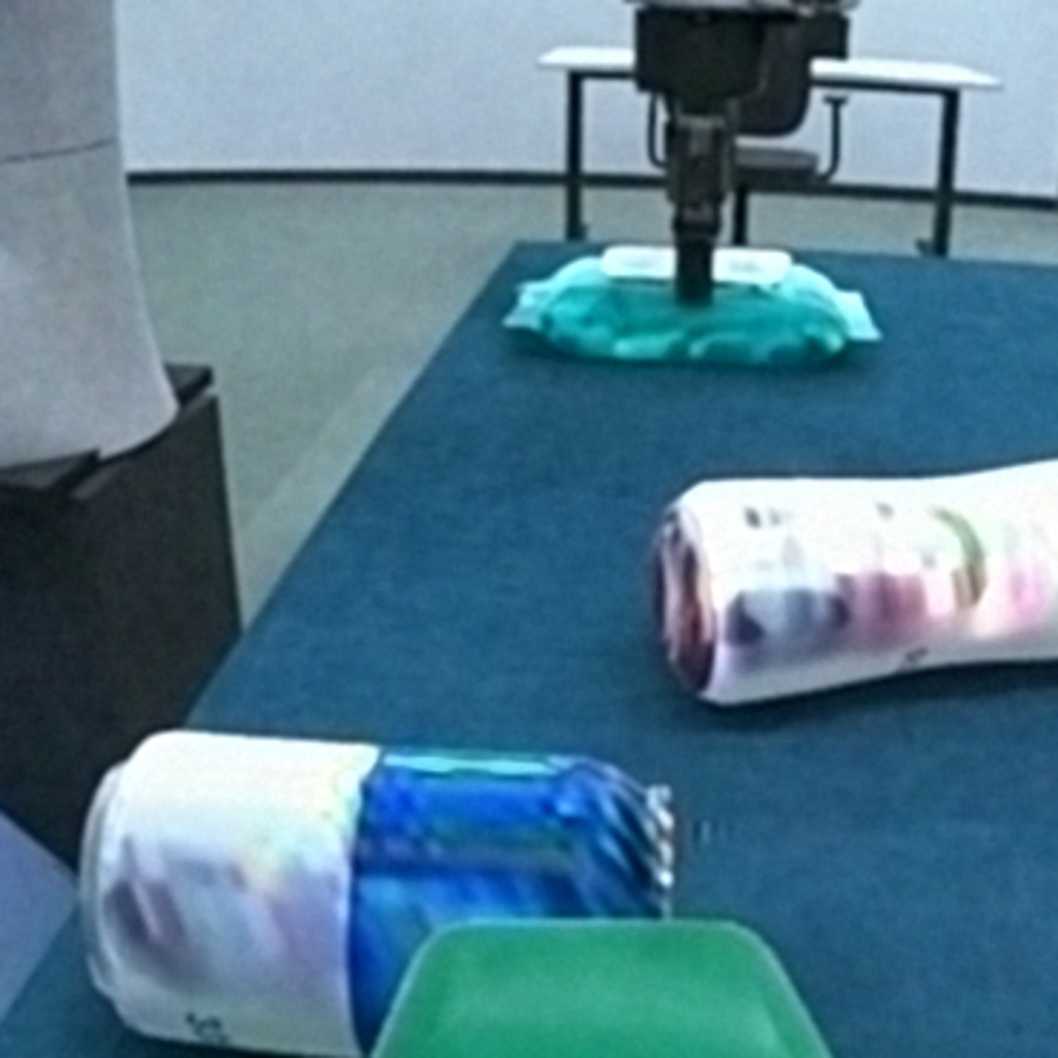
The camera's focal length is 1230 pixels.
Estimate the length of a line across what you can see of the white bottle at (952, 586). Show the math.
Actual size ≈ 5.7 cm
Edges: (941, 479), (961, 661)
Apparent size = √((961 - 941)² + (661 - 479)²) = 183 px
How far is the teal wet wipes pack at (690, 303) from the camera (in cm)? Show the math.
Actual size ≈ 20.6 cm
Edges: (519, 296), (865, 312)
Apparent size = √((865 - 519)² + (312 - 296)²) = 346 px
Depth = focal length × actual size / apparent size = 1230 × 20.6 / 346 = 73.2 cm
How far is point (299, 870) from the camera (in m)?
0.212
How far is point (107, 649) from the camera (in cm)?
54.0
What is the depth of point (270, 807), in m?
0.220
